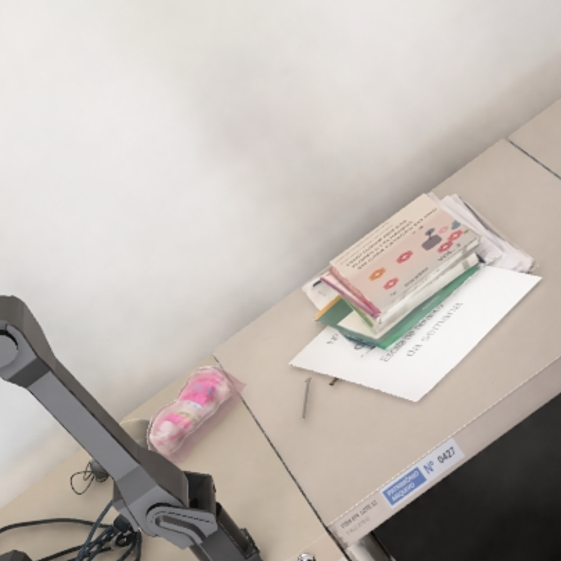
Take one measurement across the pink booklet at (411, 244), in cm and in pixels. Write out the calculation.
True size ≈ 15.0 cm
Edges: (354, 288), (451, 215)
Size in the image = √((451 - 354)² + (288 - 215)²) = 121 px
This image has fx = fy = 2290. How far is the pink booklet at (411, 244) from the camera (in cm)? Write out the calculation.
Depth = focal length · true size / size in the image = 2290 · 15.0 / 121 = 283.9 cm
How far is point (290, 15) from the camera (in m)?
2.91
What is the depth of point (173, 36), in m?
2.88
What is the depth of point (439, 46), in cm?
296.9
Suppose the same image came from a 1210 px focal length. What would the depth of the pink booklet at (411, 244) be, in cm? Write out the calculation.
Depth = focal length · true size / size in the image = 1210 · 15.0 / 121 = 150.0 cm
